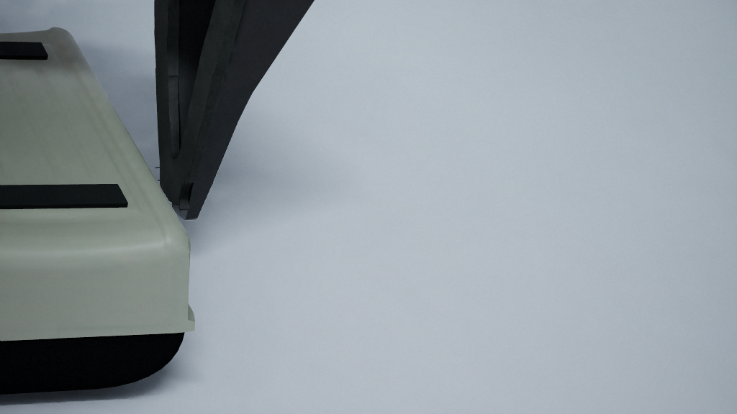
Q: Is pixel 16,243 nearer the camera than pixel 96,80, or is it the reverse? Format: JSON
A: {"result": "pixel 16,243"}
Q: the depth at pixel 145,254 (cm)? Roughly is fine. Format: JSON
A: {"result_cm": 34}
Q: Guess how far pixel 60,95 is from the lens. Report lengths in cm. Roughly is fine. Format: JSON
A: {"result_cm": 39}
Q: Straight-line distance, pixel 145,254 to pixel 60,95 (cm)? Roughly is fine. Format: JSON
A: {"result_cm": 7}
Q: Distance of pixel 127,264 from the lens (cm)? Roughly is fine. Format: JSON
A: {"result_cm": 34}
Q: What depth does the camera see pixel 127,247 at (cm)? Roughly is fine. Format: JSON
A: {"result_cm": 34}
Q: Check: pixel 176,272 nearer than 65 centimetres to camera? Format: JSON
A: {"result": true}
